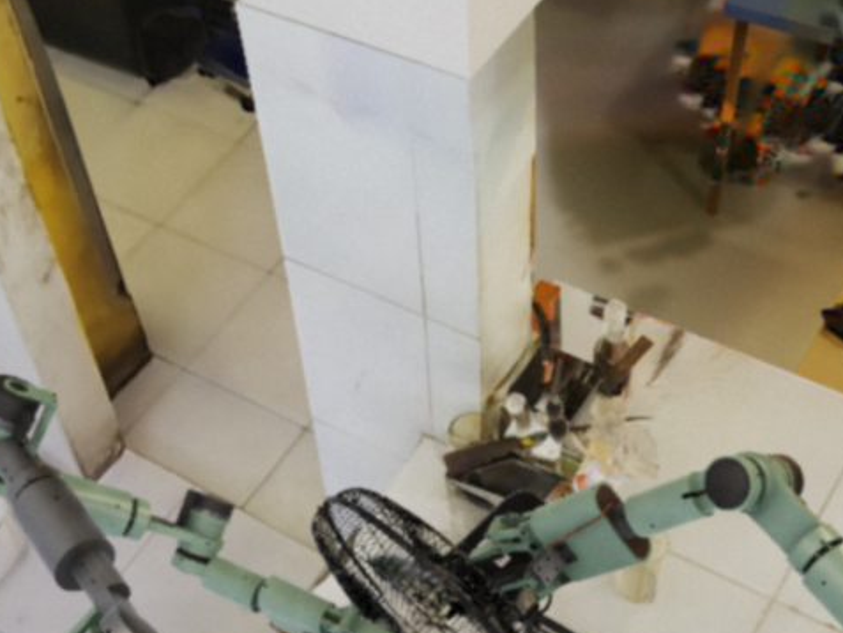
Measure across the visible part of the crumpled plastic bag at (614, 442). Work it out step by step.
Physical size ≈ 10.0 cm
Opposite edges: (613, 413), (617, 485)
Apparent size = √((617 − 613)² + (485 − 413)²) = 72 px
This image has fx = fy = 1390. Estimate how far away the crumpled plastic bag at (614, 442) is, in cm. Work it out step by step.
Depth = focal length × physical size ÷ apparent size = 1390 × 10.0 ÷ 72 = 193.1 cm
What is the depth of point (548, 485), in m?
1.924
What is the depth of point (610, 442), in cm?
190.0
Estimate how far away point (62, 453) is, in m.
3.241
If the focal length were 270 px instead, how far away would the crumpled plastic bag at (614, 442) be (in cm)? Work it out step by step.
Depth = focal length × physical size ÷ apparent size = 270 × 10.0 ÷ 72 = 37.5 cm
